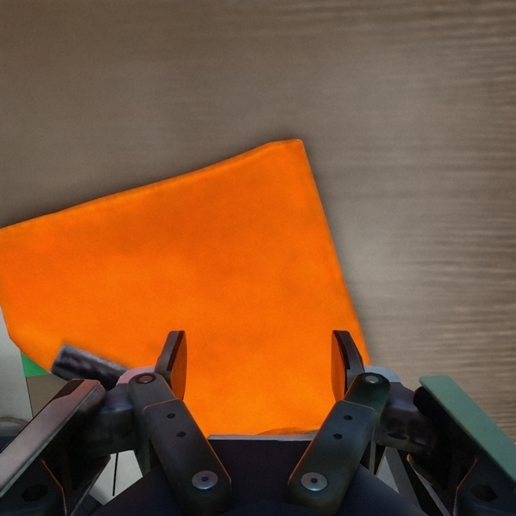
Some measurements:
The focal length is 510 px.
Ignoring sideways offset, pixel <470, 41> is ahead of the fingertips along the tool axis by 48 mm.
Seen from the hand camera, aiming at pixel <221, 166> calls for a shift up.
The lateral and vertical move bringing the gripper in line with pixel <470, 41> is 93 mm to the right and 126 mm up.
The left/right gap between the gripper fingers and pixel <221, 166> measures 17 mm to the left.
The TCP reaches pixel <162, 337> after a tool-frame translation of 48 mm to the left, 11 mm down and 32 mm forward.
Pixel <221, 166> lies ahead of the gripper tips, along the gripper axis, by 30 mm.
